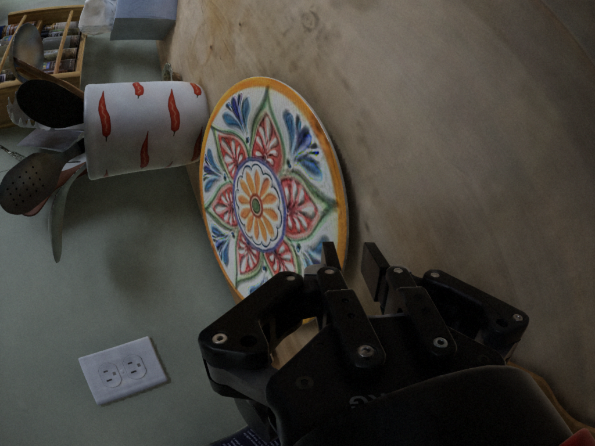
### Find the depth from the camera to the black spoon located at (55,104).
202 millimetres

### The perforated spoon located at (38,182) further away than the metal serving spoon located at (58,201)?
No

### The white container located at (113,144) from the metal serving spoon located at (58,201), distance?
104 millimetres

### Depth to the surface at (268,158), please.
260 millimetres

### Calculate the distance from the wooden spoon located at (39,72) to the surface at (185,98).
221 millimetres

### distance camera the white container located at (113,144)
277 millimetres

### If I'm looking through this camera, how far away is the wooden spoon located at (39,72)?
200 millimetres

